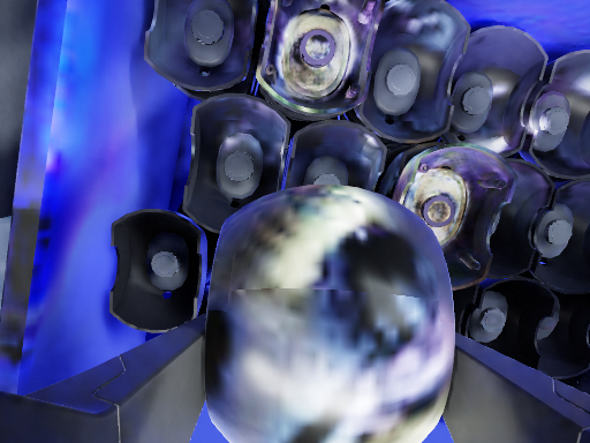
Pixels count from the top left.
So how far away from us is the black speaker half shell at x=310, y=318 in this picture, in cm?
7.7 cm, roughly.
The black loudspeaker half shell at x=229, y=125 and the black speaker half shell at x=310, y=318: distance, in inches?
Estimated: 8.0 in.
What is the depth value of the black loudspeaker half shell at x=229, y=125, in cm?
25.5 cm from the camera.
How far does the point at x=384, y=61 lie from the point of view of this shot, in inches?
Roughly 10.0 in.
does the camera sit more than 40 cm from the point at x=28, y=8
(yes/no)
No
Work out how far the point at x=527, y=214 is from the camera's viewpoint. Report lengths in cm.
28.5 cm.
